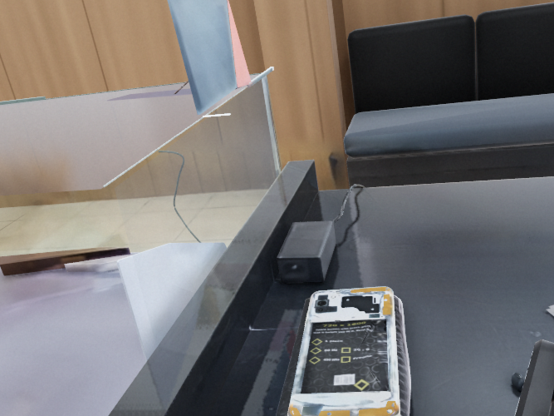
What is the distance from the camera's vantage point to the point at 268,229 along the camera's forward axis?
0.611 metres

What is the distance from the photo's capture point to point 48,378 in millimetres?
667

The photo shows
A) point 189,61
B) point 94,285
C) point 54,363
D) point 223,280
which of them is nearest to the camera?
point 223,280

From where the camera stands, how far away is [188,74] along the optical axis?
560 mm

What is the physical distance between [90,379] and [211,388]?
11.16 inches

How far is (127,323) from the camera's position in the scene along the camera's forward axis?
756 mm

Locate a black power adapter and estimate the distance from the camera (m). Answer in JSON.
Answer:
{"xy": [306, 240], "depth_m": 0.611}

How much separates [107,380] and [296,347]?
1.002 ft

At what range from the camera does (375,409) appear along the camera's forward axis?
355mm

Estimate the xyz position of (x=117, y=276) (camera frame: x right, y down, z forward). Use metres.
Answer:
(-0.258, 0.111, 0.895)

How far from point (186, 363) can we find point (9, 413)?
33.3cm

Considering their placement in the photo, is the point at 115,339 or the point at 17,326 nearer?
the point at 115,339

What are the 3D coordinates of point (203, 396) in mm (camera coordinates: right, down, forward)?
(-56, 144, 418)

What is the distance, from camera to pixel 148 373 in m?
0.405

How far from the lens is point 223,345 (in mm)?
459

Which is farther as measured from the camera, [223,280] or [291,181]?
[291,181]

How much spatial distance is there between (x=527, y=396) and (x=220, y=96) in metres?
0.492

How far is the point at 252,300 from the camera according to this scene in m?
0.532
